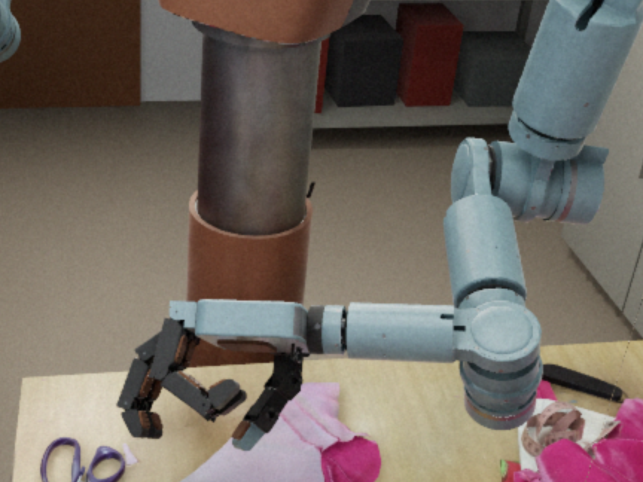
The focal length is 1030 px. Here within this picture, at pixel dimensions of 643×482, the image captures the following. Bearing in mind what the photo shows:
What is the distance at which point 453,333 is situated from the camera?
855 mm

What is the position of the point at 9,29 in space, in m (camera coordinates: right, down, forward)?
(-0.385, -0.262, 1.252)

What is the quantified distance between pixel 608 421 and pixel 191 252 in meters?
0.53

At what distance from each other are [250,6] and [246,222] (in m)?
0.28

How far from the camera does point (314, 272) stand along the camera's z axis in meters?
2.73

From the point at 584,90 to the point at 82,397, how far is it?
2.009ft

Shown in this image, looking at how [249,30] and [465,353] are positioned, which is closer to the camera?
[465,353]

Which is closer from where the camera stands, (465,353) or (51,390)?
(465,353)

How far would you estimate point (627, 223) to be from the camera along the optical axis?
2.58 m

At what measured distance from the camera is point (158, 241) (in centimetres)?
278.9

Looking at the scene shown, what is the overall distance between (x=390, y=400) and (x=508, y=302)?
1.094 ft

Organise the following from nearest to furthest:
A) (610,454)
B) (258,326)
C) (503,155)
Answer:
(258,326) → (503,155) → (610,454)

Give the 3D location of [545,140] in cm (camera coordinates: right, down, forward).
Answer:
(20.9, -9.4, 98.4)

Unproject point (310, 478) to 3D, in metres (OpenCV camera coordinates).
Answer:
(-0.011, 0.236, 1.024)

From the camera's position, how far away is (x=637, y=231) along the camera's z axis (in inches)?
99.99

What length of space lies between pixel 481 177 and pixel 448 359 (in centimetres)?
22.8

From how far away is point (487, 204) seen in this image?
38.53 inches

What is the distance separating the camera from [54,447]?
1.05 metres

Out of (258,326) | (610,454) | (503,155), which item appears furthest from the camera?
(610,454)

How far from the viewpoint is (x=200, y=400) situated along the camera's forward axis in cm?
84.0

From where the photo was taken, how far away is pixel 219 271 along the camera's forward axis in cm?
126.8

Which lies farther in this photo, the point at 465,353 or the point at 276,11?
the point at 276,11

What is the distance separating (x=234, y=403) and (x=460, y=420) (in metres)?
0.38
